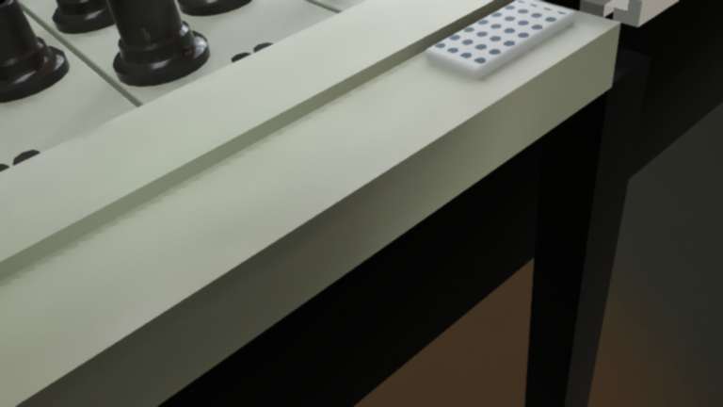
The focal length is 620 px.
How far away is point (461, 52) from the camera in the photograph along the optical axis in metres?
0.329

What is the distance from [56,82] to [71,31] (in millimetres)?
77

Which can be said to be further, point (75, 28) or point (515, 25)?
point (75, 28)

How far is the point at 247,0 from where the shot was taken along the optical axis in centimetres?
45.1

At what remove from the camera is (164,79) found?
37.2 cm

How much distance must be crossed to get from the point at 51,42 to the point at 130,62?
11.3 cm

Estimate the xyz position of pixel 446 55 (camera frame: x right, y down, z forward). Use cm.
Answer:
(4.5, -7.8, 32.9)

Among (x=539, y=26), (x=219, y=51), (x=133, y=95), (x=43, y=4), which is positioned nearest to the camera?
(x=539, y=26)

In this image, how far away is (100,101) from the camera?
1.204 ft

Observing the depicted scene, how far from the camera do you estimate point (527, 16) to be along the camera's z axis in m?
0.350

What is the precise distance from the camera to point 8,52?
0.376 meters

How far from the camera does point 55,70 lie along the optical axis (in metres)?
0.392

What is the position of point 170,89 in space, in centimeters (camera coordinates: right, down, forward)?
(-11.2, -6.7, 36.7)

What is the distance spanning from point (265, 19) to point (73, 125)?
14.8cm

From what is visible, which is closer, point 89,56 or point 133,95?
point 133,95

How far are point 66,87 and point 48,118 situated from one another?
0.119 ft

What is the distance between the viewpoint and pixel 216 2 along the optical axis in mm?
440
